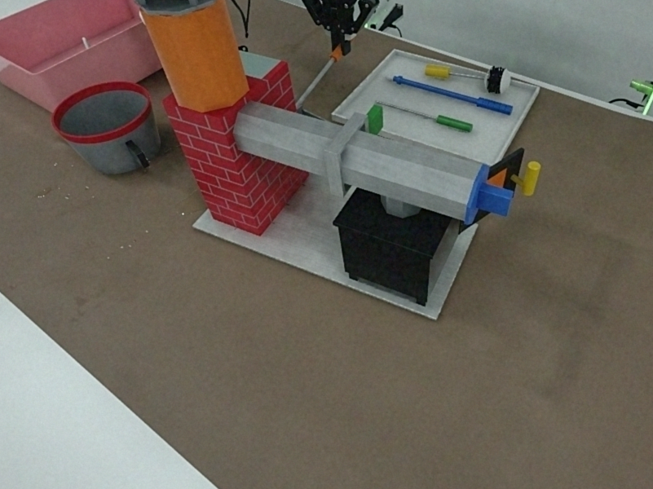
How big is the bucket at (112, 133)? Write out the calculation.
Physical size ≈ 15.1 cm
Edge pixels: (94, 84), (115, 173)
Apparent size = √((115 - 94)² + (173 - 84)²) = 91 px
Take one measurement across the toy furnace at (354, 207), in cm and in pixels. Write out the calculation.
Physical size ≈ 39.9 cm
Edge pixels: (169, 84), (456, 275)
Apparent size = √((456 - 169)² + (275 - 84)²) = 345 px
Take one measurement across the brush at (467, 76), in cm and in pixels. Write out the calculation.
Physical size ≈ 15.8 cm
Edge pixels: (424, 72), (510, 81)
Apparent size = √((510 - 424)² + (81 - 72)²) = 86 px
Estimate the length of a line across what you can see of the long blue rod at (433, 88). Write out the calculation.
Physical size ≈ 24.1 cm
Edge pixels: (385, 75), (511, 111)
Apparent size = √((511 - 385)² + (111 - 75)²) = 131 px
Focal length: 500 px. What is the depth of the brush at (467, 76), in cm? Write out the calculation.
Depth = focal length · physical size / apparent size = 500 · 15.8 / 86 = 91.9 cm
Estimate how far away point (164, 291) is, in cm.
63.0
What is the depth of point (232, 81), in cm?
53.0
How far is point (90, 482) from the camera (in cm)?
48.5
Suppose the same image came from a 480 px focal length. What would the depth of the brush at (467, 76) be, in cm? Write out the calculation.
Depth = focal length · physical size / apparent size = 480 · 15.8 / 86 = 88.2 cm
